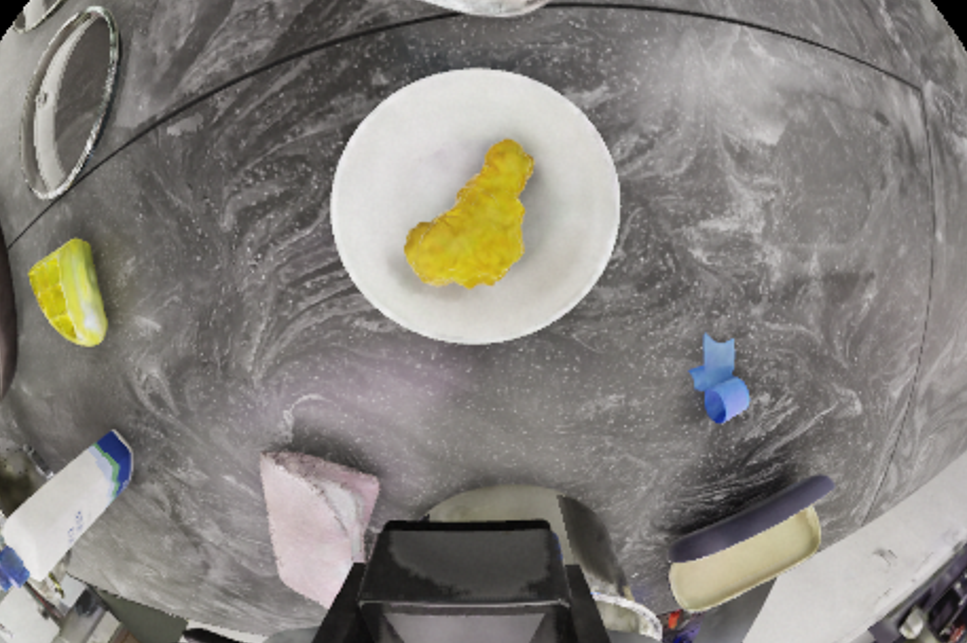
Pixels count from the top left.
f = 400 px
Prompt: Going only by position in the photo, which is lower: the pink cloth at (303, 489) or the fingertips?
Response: the fingertips

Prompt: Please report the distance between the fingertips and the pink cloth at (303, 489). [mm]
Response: 164 mm

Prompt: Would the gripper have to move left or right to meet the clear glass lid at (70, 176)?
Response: left

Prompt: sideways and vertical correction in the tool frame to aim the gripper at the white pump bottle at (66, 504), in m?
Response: left by 0.305 m / down by 0.051 m

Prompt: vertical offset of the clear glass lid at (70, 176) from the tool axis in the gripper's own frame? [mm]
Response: up by 193 mm

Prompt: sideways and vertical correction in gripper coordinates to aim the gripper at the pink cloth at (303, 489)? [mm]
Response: left by 105 mm / down by 26 mm

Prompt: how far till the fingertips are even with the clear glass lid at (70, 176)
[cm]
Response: 7.5 cm

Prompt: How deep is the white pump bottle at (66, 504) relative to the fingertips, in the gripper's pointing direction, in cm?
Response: 6.6 cm

